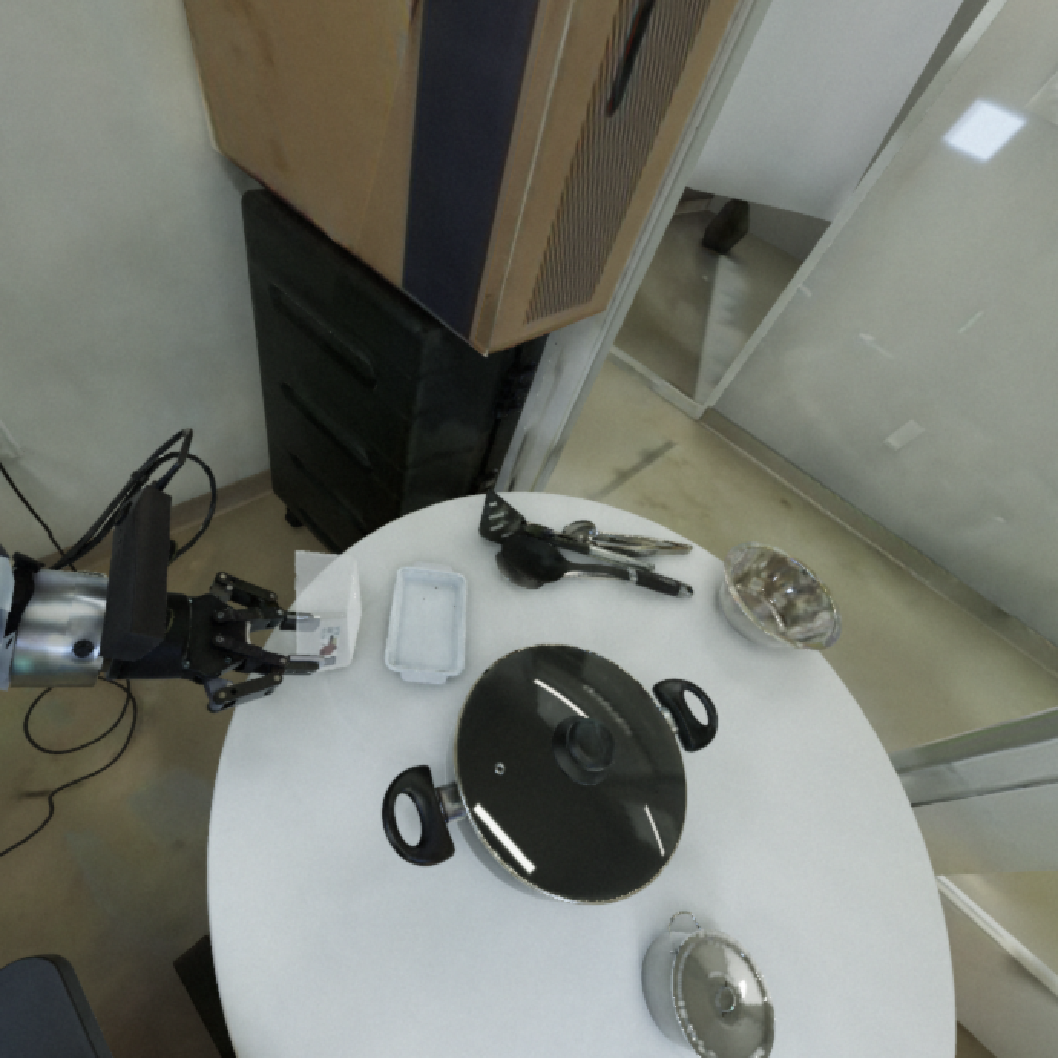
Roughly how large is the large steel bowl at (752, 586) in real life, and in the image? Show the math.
True span ~ 18.1 cm
Edge pixels: (719, 590), (835, 601)
Span in pixels = sqrt((835 - 719)**2 + (601 - 590)**2) = 117 px
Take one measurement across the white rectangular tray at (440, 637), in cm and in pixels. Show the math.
True span ~ 10.0 cm
Edge pixels: (389, 620), (466, 624)
Span in pixels = sqrt((466 - 389)**2 + (624 - 620)**2) = 77 px
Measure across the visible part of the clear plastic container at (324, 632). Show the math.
True span ~ 6.2 cm
Edge pixels: (296, 611), (361, 611)
Span in pixels = 361 - 296 = 65 px
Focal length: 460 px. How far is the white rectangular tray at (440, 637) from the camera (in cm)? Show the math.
Depth = focal length * true span / span in pixels = 460 * 10.0 / 77 = 59.7 cm
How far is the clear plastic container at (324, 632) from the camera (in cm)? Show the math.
Depth = focal length * true span / span in pixels = 460 * 6.2 / 65 = 43.9 cm
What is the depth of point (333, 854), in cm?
46.3
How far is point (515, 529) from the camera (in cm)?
73.7
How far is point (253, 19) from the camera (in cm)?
65.0
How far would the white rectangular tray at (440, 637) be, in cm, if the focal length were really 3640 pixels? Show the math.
Depth = focal length * true span / span in pixels = 3640 * 10.0 / 77 = 472.7 cm
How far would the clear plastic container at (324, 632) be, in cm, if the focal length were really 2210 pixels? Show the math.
Depth = focal length * true span / span in pixels = 2210 * 6.2 / 65 = 210.8 cm
